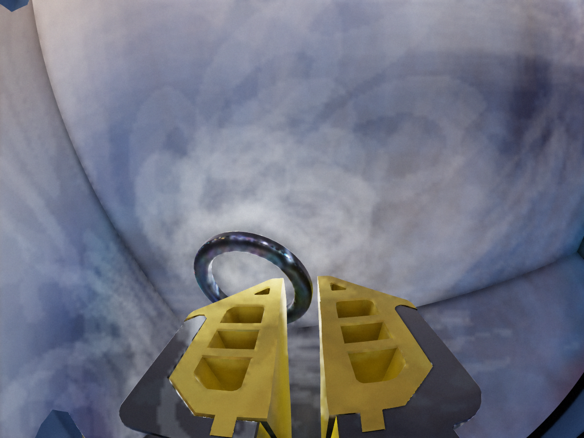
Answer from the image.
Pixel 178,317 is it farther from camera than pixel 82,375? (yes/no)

yes

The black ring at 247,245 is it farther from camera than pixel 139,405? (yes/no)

yes

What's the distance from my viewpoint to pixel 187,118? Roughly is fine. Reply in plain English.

Roughly 3 inches from the viewpoint.

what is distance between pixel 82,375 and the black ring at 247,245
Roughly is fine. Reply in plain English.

Around 3 inches.

